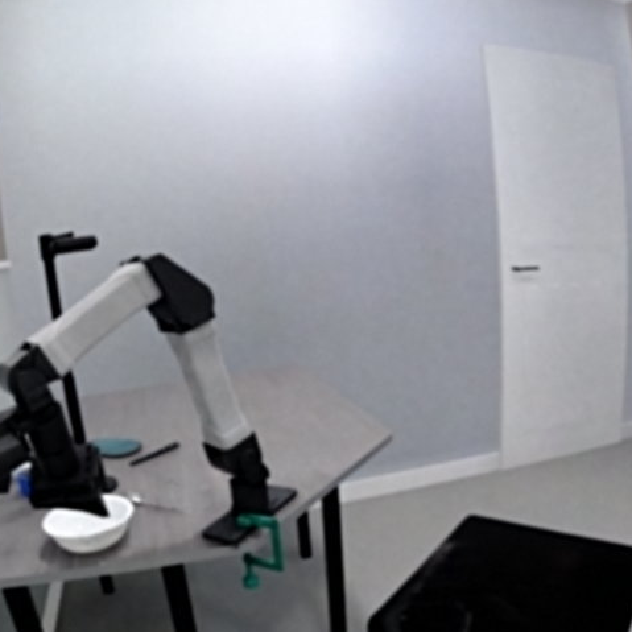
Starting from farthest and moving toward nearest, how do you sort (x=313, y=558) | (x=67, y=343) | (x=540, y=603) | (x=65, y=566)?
1. (x=313, y=558)
2. (x=540, y=603)
3. (x=65, y=566)
4. (x=67, y=343)

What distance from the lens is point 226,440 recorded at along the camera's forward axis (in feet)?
2.88

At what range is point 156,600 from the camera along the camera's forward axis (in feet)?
6.18

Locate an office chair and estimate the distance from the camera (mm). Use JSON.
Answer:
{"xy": [470, 610], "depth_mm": 982}

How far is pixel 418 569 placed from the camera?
1144 millimetres

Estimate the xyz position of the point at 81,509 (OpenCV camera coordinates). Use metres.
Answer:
(-0.338, 0.272, 0.782)

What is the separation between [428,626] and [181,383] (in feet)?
4.10

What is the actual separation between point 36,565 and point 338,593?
88.4 centimetres

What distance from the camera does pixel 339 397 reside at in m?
1.64

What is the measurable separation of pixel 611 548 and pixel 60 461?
1.11 meters

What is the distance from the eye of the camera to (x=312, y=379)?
1.87 m

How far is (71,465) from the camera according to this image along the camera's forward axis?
743 millimetres

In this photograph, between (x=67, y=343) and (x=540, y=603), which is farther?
(x=540, y=603)

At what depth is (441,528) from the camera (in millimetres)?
2286

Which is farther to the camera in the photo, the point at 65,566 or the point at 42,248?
the point at 42,248

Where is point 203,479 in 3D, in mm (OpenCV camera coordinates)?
(-221, 320, 1135)

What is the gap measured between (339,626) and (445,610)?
0.59m

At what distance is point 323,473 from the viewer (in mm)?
1128
